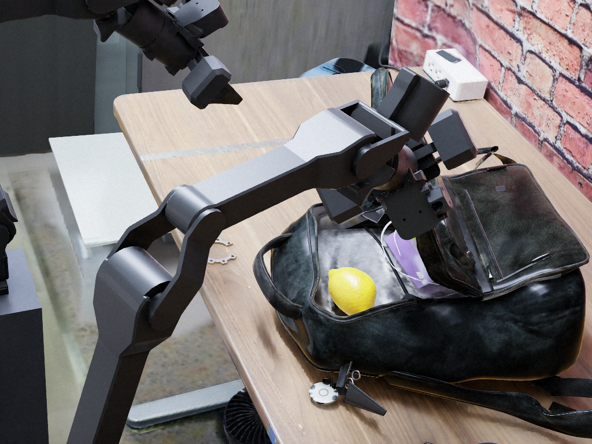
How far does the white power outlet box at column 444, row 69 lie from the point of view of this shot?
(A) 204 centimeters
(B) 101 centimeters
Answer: (A)
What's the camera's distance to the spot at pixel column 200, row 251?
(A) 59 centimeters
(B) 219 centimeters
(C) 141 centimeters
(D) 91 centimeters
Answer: (D)
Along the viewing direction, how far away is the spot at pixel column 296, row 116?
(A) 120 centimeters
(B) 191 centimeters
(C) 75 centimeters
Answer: (B)
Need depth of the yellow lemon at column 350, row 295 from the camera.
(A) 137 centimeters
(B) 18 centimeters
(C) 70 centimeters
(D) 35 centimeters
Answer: (A)
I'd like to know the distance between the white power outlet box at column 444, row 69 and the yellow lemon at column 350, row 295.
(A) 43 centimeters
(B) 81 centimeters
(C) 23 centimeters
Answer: (B)
